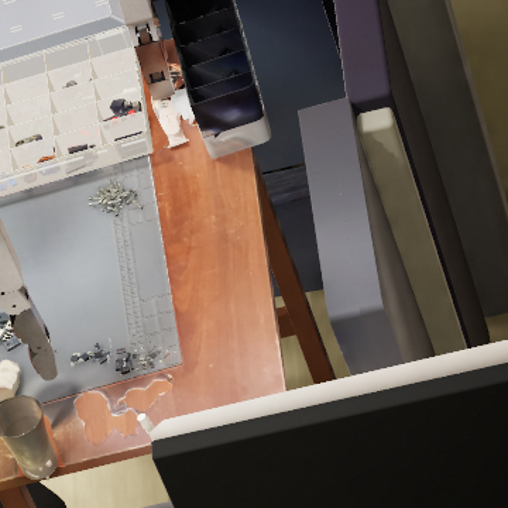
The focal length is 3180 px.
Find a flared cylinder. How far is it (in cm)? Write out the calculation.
Position in the image: (26, 446)
Edges: (6, 400), (54, 471)
Size in pixels = √((54 - 6)² + (471 - 400)²) = 86 px
Physical size ≈ 11.2 cm
Distance from the camera = focal length · physical size / size in pixels = 3180 · 11.2 / 86 = 414.1 cm
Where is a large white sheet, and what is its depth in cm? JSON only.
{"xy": [189, 422], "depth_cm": 370.5}
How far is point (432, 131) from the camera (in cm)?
470.7
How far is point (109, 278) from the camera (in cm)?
426.0
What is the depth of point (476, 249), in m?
4.88
